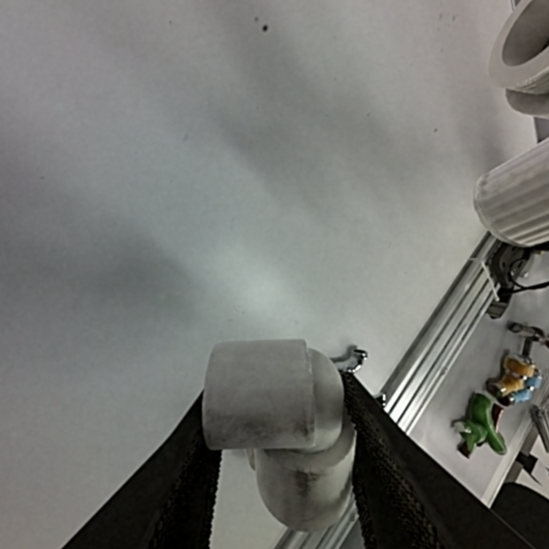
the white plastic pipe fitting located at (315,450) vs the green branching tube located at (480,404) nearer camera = The white plastic pipe fitting
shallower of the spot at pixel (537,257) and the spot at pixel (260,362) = The spot at pixel (260,362)
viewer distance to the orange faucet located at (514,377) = 17 in
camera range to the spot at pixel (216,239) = 7 in
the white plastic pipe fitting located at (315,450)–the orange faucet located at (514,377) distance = 24 in
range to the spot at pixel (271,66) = 7 in
